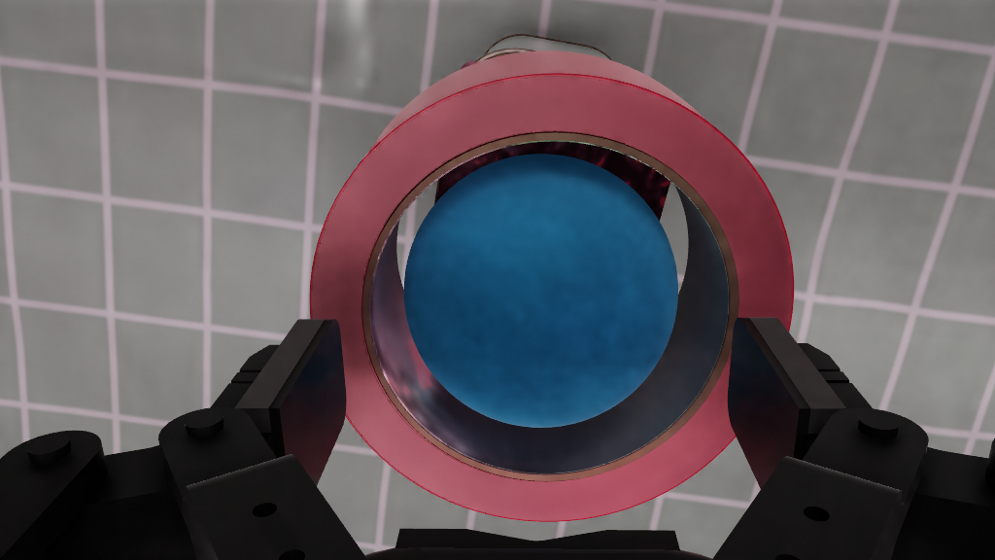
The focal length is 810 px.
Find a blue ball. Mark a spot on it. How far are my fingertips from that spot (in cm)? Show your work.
Where the fingertips would meet: at (534, 360), depth ≈ 15.6 cm
Blue ball: at (539, 344), depth ≈ 15.3 cm
Forward = object depth − fingertip depth = 15.3 − 15.6 = -0.3 cm
Right of the fingertips ≈ 0.1 cm
Down from the fingertips ≈ -0.3 cm
Straight-line distance = √(forward² + right² + down²) = √((-0.3)² + 0.1² + (-0.3)²) = 0.4 cm
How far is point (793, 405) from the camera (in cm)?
11.6
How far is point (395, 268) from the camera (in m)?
0.21
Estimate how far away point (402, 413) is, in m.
0.18
